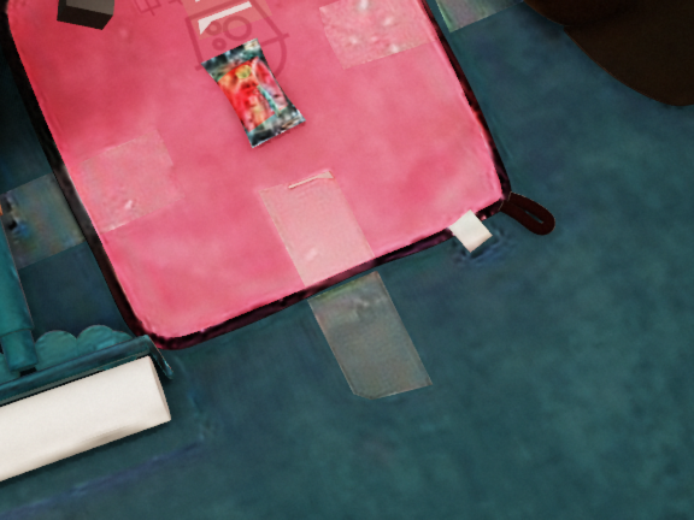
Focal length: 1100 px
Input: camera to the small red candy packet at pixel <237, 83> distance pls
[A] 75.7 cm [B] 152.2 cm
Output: A
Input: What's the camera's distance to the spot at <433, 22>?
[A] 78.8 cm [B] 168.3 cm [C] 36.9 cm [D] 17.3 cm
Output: A
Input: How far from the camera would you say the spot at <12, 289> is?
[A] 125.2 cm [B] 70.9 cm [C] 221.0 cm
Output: B
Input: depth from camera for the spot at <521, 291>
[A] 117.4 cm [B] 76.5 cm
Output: B
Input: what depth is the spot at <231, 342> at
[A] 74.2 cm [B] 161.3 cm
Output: A
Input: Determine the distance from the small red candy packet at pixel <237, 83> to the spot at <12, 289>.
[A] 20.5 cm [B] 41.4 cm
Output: A
